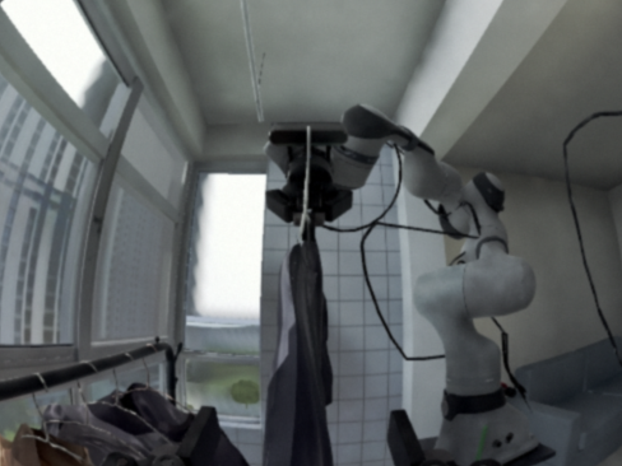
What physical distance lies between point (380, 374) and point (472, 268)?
1373 millimetres

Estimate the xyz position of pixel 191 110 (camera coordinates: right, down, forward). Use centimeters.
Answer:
(-75.1, -77.2, 165.6)

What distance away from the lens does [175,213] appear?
173.2 cm

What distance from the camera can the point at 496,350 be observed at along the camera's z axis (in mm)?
430

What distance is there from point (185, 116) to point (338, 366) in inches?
68.07

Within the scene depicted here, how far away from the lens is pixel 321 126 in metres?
0.436

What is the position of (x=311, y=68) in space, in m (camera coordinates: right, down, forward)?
(0.001, -0.943, 1.517)

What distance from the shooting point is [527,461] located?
0.320 m

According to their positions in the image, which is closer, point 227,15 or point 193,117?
point 227,15

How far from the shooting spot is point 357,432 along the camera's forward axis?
1497 mm

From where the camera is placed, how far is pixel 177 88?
1.398 meters

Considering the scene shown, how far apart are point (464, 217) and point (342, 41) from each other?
3.795 ft

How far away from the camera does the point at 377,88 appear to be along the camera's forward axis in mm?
1660

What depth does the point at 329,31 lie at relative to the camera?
125.4 centimetres

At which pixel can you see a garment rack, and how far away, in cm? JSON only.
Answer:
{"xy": [107, 363], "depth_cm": 37.6}

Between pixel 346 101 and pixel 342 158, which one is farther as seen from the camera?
pixel 346 101

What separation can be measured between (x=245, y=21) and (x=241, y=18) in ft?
1.343

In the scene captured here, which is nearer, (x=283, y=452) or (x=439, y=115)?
(x=283, y=452)
